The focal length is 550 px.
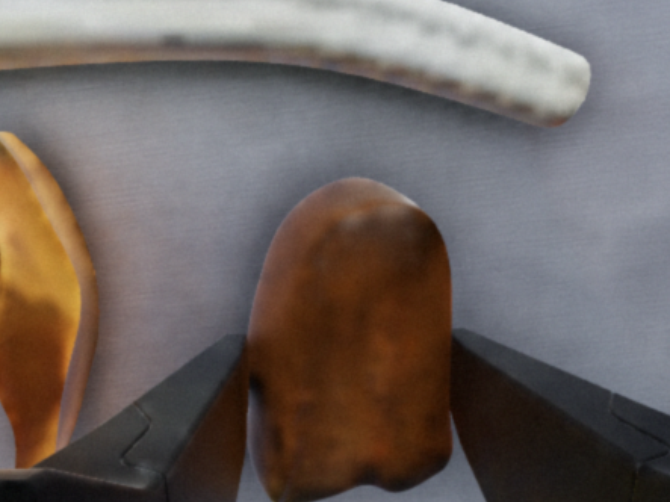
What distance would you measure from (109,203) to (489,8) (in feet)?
0.311

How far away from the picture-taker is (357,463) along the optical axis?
98 mm

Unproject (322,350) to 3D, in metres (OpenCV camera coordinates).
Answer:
(-0.002, 0.016, 0.089)

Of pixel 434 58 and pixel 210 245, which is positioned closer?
pixel 434 58

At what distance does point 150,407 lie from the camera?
2.74 inches

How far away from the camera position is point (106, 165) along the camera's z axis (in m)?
0.119

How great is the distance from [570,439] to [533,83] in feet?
0.209

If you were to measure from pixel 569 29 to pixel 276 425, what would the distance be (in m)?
0.104

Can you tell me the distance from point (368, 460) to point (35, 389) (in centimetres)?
6.6

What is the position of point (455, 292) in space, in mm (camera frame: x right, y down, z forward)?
(27, 9, 131)

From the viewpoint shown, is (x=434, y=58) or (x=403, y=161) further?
(x=403, y=161)

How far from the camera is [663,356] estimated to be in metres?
0.138

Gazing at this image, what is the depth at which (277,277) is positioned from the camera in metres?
0.096

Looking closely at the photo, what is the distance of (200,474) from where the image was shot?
67mm

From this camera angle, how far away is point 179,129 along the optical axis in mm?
119

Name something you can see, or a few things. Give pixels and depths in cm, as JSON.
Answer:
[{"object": "orange-brown twisted food", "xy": [20, 210], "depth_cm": 9.9}]

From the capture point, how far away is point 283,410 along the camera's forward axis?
0.093 meters

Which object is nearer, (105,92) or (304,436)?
(304,436)
